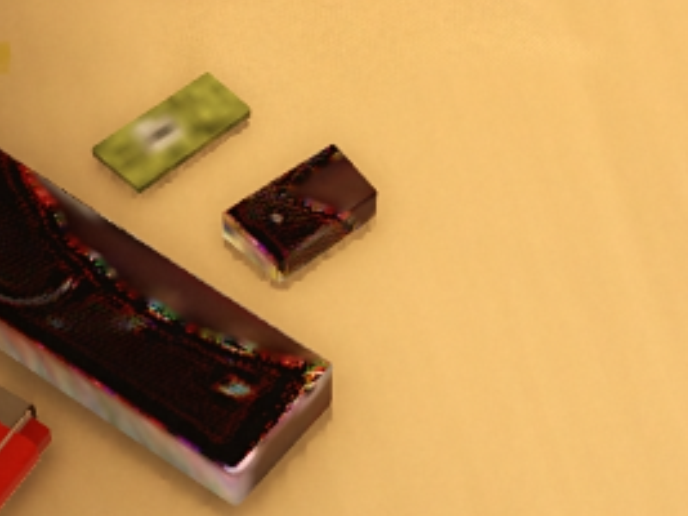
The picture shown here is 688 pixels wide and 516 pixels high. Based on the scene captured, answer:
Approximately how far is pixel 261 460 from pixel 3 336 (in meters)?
0.094

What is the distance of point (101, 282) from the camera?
0.674 m

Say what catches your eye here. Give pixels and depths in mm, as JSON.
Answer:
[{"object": "small dark box", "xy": [274, 236], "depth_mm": 695}, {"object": "flat green block", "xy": [137, 143], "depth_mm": 726}]

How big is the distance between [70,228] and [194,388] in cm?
7.3

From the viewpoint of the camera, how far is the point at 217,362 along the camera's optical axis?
2.158ft

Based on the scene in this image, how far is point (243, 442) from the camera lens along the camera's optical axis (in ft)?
2.106

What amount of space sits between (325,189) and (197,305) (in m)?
0.066

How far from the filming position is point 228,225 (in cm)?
70.2

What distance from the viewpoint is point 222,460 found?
638mm

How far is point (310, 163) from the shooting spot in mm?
712

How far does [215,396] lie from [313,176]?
9.5cm

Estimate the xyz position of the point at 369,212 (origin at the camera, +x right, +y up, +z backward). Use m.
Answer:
(0.009, 0.015, -0.711)

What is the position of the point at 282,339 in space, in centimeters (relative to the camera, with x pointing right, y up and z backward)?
(-1.9, -2.5, -66.3)

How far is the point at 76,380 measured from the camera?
26.07 inches

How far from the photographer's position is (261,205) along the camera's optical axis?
702 mm
